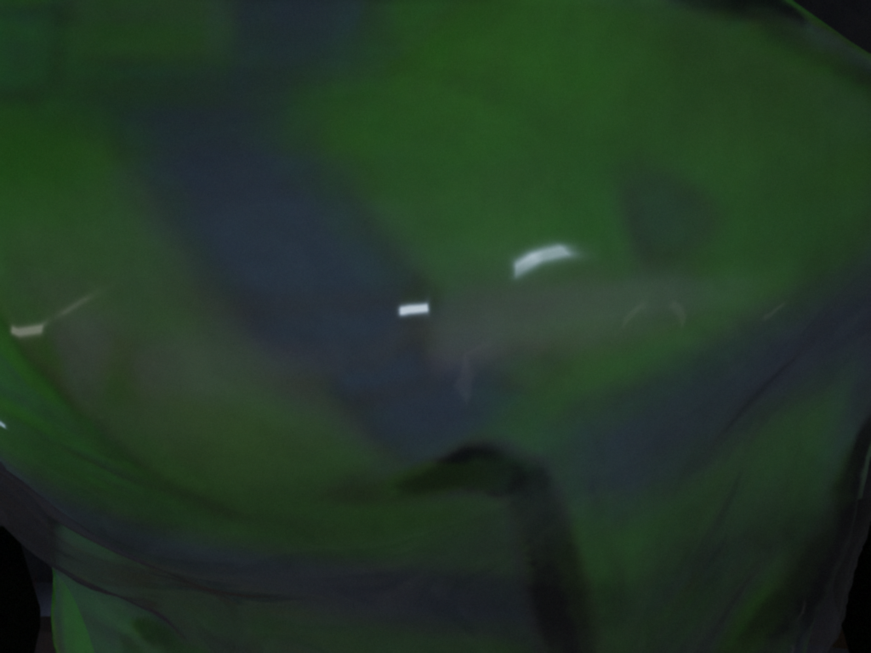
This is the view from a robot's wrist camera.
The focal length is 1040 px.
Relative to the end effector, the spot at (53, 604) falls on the left.
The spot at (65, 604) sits 5.9 cm from the gripper's fingertips.
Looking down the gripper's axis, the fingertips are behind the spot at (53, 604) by 2.0 cm.
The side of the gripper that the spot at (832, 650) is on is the right.
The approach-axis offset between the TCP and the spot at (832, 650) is 4.9 cm.
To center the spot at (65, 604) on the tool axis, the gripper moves 5.1 cm left and 2.5 cm down.
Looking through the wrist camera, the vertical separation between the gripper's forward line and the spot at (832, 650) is 6.9 cm down.
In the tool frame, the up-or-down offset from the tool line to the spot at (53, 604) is 2.7 cm down.
